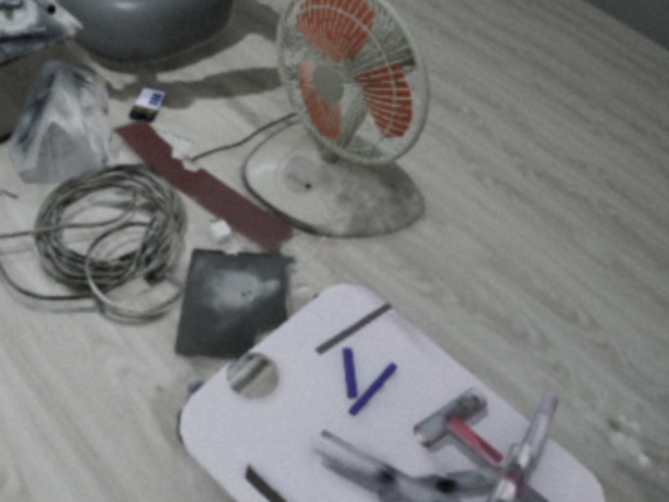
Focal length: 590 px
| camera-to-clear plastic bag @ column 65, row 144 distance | 131.2 cm |
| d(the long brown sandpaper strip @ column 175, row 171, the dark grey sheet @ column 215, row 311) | 43.9 cm |
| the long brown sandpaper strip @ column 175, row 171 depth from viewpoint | 145.8 cm |
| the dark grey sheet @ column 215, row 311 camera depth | 121.6 cm |
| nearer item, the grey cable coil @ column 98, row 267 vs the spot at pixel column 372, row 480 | The spot at pixel column 372, row 480 |
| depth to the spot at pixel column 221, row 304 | 123.0 cm |
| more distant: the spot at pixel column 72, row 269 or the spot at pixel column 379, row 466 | The spot at pixel column 72, row 269 |
